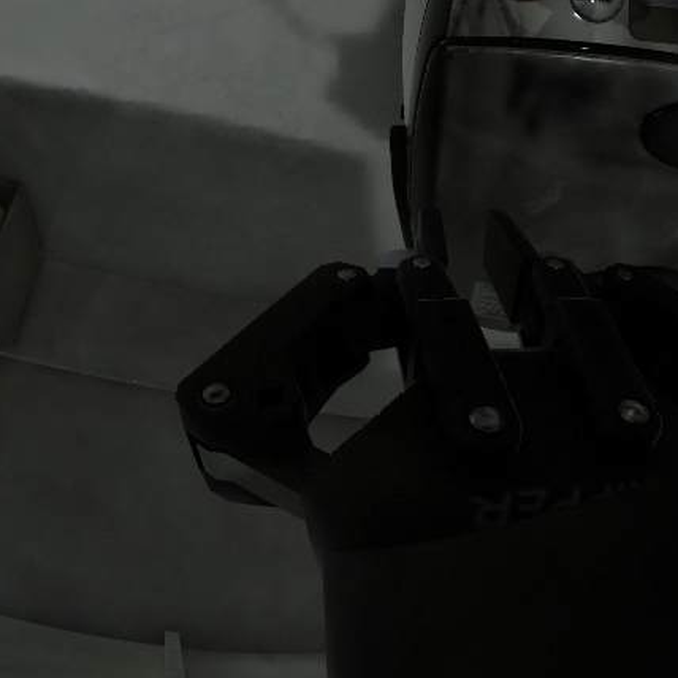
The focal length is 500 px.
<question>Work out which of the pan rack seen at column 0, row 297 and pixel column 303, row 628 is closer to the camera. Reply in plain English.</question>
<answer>That's the pan rack seen at column 0, row 297.</answer>
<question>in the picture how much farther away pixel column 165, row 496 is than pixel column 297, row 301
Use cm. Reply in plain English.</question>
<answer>By about 52.2 cm.</answer>
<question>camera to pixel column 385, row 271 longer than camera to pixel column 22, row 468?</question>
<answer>nope</answer>
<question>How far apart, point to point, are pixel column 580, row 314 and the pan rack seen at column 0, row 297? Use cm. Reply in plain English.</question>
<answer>62.5 cm or so.</answer>
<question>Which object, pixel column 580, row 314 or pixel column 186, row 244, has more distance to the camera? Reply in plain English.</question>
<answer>It's pixel column 186, row 244.</answer>
